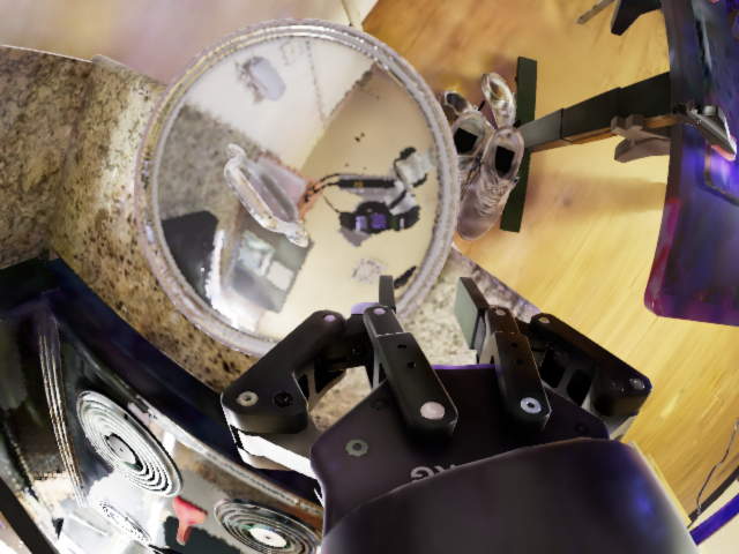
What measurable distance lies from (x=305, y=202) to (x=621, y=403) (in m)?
0.24

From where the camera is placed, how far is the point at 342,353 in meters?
0.12

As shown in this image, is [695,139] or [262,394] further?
[695,139]

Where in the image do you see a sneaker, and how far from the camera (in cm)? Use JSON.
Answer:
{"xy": [480, 203], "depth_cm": 70.3}

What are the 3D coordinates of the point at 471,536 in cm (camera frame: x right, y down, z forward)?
(1.2, 3.1, 3.0)

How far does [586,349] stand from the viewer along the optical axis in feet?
0.32

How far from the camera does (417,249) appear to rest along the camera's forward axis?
26.7 cm

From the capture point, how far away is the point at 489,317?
12.1 cm

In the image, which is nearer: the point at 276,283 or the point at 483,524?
the point at 483,524

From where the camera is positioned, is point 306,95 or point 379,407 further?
point 306,95

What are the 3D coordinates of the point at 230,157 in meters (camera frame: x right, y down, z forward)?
(-0.116, -0.100, 0.245)

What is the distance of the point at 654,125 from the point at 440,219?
0.869 ft

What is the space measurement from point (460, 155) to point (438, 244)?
1.604 ft

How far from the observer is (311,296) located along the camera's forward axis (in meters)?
0.28

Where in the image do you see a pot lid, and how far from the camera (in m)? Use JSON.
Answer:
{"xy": [244, 157], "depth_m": 0.243}

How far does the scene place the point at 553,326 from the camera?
114mm

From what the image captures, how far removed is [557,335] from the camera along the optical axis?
0.357 ft

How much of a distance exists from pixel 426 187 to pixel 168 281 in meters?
0.27

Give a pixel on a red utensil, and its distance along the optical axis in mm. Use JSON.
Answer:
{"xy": [187, 517], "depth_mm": 348}

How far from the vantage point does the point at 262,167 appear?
0.24 meters
